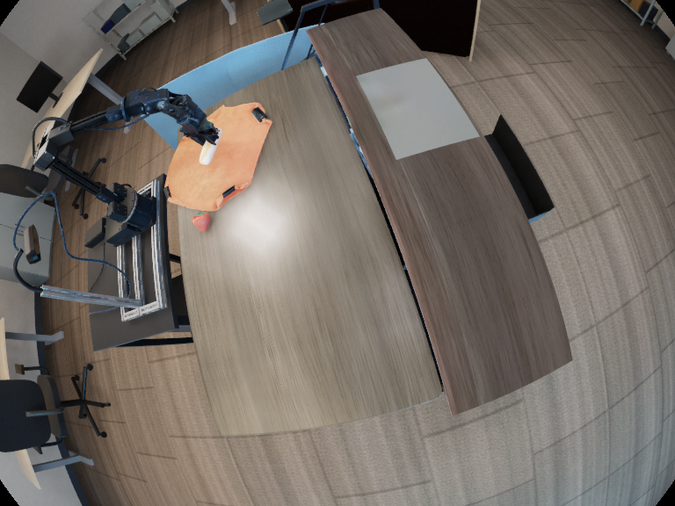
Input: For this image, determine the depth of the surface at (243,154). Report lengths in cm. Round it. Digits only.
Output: 59
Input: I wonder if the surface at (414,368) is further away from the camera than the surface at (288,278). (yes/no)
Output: no
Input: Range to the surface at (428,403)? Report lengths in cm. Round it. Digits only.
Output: 106
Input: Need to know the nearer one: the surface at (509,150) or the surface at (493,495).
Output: surface at (509,150)
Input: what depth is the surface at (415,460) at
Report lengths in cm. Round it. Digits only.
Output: 100
